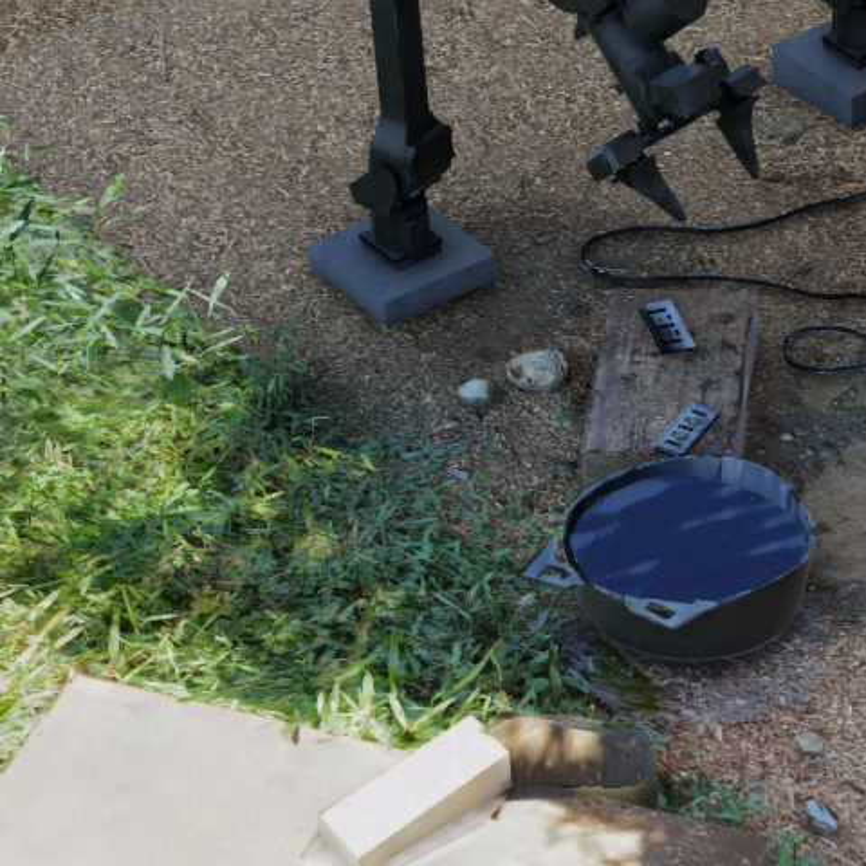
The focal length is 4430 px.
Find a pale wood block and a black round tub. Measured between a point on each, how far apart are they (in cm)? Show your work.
Pale wood block: at (424, 807), depth: about 371.8 cm
Black round tub: at (724, 596), depth: about 407.0 cm
Offset in the image plane: about 30.2 cm
Depth offset = 407.0 - 371.8 = 35.2 cm
Straight-line distance = sqrt(offset in the image plane^2 + depth offset^2) = sqrt(30.2^2 + 35.2^2) = 46.4 cm
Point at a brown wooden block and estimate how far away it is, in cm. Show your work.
Pixel: (666, 383)
Edge pixels: (593, 388), (746, 395)
Span in pixels = sqrt((746 - 593)^2 + (395 - 388)^2) = 153 px
Physical span: about 15.0 cm
Depth = focal length * physical span / span in pixels = 4430 * 15.0 / 153 = 434.3 cm
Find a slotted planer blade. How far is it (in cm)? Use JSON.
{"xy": [677, 433], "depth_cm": 428.5}
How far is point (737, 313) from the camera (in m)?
4.446
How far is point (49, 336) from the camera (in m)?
4.471
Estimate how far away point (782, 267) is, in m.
4.620
